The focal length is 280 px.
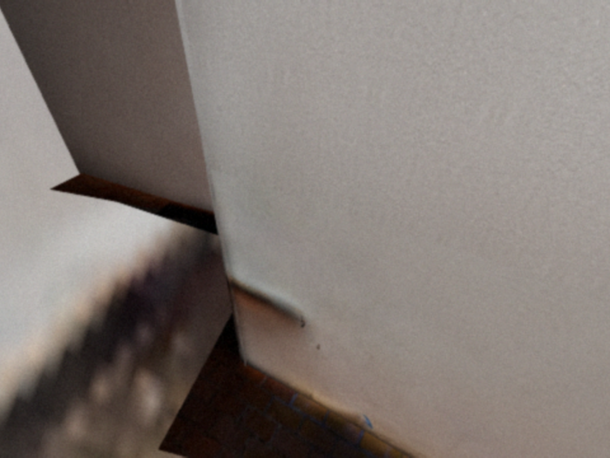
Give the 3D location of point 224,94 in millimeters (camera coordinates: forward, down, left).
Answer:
(1096, -507, 297)

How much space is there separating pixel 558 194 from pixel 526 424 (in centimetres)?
110.3

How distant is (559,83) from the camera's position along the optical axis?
0.607m

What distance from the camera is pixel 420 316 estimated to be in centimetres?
116.3

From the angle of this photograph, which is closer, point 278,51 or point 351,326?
point 278,51

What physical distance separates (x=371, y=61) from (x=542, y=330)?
104.6cm

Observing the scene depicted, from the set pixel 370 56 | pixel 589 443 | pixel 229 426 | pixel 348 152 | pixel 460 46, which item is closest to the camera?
pixel 460 46

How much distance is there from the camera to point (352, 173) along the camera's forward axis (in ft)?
3.245

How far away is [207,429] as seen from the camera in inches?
79.15

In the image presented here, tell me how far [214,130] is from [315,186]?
1.642 ft

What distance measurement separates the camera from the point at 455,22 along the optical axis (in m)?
0.650

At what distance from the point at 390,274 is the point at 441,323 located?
0.298 metres

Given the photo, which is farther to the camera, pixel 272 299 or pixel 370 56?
pixel 272 299

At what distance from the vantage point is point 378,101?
0.827 m

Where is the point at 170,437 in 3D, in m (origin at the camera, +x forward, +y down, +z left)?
(1.983, 1.403, 0.889)

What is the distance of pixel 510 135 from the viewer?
702 millimetres

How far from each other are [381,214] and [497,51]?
55.1cm

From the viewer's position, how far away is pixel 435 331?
1.166 meters

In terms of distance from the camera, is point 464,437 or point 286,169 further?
point 464,437

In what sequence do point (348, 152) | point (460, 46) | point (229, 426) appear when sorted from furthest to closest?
point (229, 426) > point (348, 152) > point (460, 46)

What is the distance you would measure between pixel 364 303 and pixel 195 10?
50.81 inches

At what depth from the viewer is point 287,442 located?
6.350 ft

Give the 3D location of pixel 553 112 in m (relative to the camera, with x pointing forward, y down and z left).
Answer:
(0.637, -0.279, -0.600)
